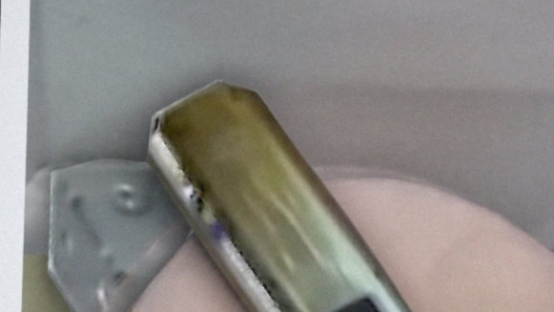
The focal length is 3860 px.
Please determine how far apart the point at (396,205) and the point at (334,196) are. Measure in cm. Format: JSON
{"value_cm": 1.3}
Range to the point at (194,230)? Measure in cm. Format: JSON
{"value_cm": 79.0}
What's the distance to the point at (281,281) from the camera position? Measure in cm. Format: JSON
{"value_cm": 77.4}
Say the depth of the point at (169,214). Measure in cm. Format: JSON
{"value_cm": 82.0}
I want to know how far the point at (396,205) is from the camera. Measure in cm. Format: JSON
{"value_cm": 79.9}
